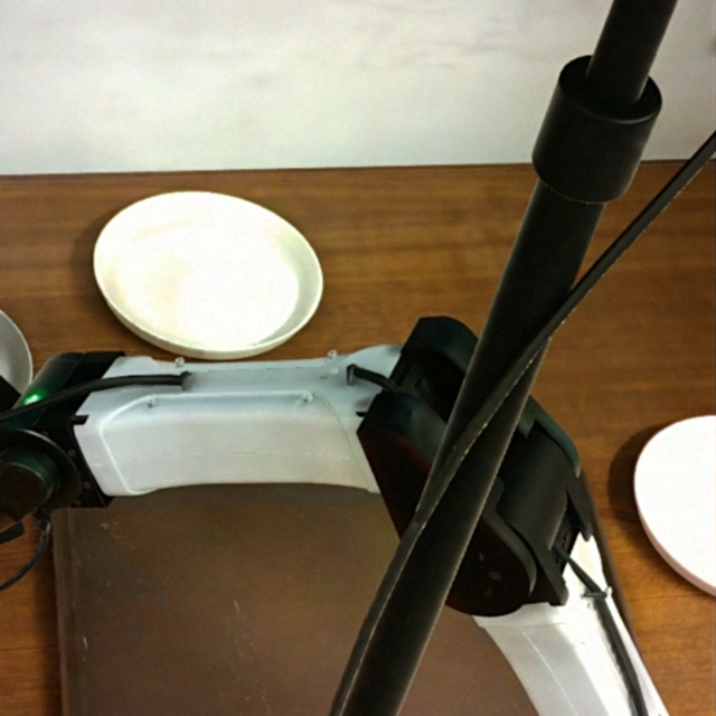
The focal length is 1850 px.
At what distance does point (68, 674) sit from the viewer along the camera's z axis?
1210 millimetres

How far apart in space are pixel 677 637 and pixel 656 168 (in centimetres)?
54.5

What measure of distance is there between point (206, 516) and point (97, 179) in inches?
14.74

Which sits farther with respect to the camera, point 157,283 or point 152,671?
point 157,283

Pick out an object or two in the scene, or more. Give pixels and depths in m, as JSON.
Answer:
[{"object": "white plate", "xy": [201, 294], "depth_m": 1.497}, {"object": "cable", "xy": [649, 213], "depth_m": 0.599}]

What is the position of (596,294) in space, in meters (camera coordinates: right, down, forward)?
(0.205, -0.054, 1.593)

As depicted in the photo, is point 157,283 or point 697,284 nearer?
point 157,283

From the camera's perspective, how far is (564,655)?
95.5 centimetres

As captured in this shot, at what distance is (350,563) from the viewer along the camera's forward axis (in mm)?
1333

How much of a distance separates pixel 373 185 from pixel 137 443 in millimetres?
711

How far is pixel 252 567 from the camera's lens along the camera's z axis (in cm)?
131.4

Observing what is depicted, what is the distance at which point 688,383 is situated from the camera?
153.7cm

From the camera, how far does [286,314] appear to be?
4.917ft

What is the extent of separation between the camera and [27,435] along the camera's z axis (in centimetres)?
98.6

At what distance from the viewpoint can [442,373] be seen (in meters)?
0.94

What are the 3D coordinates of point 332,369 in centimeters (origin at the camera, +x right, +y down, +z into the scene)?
(-1.3, 0.6, 93.0)

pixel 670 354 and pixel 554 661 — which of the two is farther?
pixel 670 354

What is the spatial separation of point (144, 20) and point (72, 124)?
0.12 m
